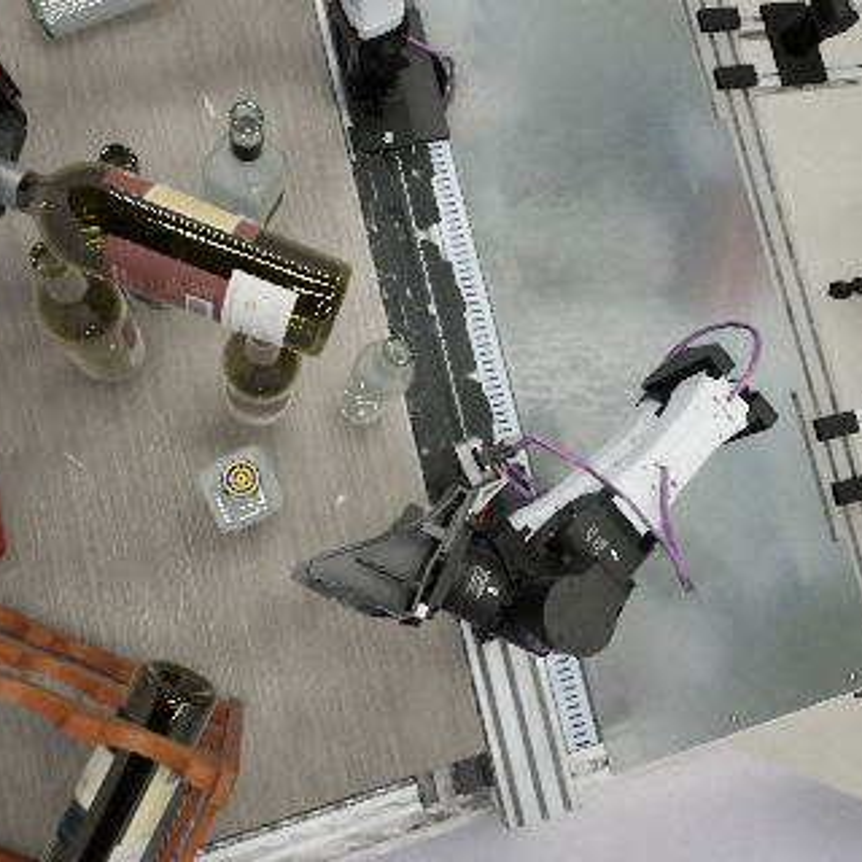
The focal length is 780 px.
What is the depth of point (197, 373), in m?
0.888
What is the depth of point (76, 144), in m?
0.895
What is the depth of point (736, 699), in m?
0.979
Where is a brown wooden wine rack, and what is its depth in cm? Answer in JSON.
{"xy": [224, 750], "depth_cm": 63.7}
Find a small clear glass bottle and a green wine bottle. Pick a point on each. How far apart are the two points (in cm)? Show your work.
Small clear glass bottle: pixel (381, 378), depth ~ 72.4 cm
Green wine bottle: pixel (268, 278), depth ~ 51.3 cm
Gap in the image plane ~ 8.0 cm
Depth gap = 72.4 - 51.3 = 21.1 cm
Distance = sqrt(gap in the image plane**2 + depth gap**2) = sqrt(8.0**2 + 21.1**2) = 22.6 cm
